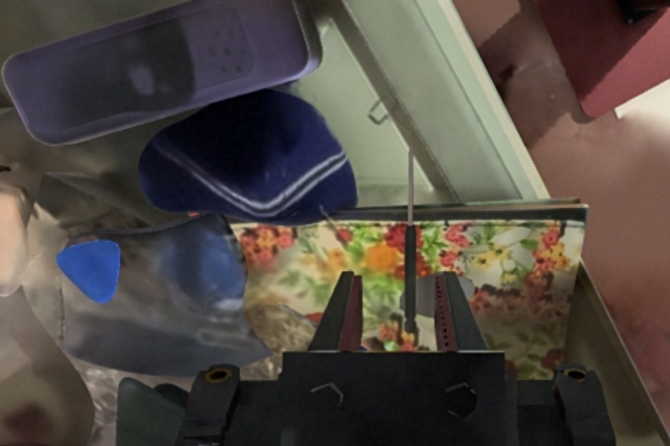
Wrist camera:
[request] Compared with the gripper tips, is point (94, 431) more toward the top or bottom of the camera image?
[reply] Bottom.
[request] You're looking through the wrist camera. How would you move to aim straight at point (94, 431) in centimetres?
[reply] 13.3 centimeters left, 7.0 centimeters down.
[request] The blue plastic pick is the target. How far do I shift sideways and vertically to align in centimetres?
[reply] 11.8 centimeters left, 0.2 centimeters up.
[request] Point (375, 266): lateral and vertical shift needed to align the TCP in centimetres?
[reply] 1.0 centimeters left, 0.0 centimeters up.
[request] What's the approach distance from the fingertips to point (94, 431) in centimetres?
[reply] 1.9 centimeters.
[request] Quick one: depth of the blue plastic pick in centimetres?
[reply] 23.3 centimeters.
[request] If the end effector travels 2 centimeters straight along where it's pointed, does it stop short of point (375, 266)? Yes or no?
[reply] Yes.
